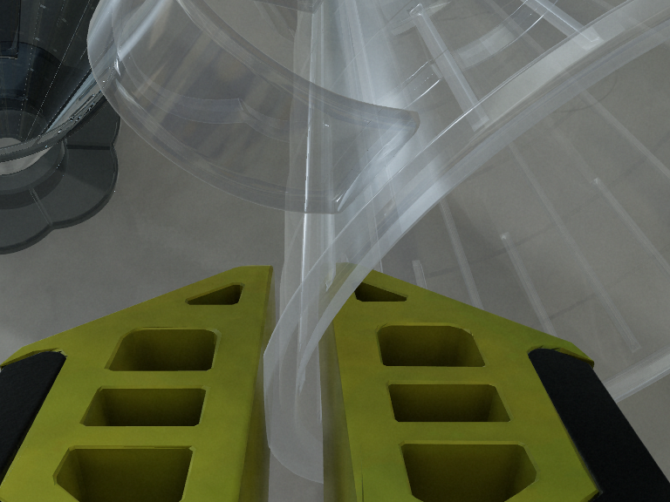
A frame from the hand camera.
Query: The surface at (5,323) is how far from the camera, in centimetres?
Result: 37.6 centimetres
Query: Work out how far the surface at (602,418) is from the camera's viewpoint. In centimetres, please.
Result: 9.0 centimetres
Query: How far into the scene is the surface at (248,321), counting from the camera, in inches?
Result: 4.3 inches
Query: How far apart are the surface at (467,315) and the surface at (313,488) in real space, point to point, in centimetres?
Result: 27.0 centimetres
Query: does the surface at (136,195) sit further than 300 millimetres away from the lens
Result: yes
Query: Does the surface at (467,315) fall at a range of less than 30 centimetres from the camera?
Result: yes
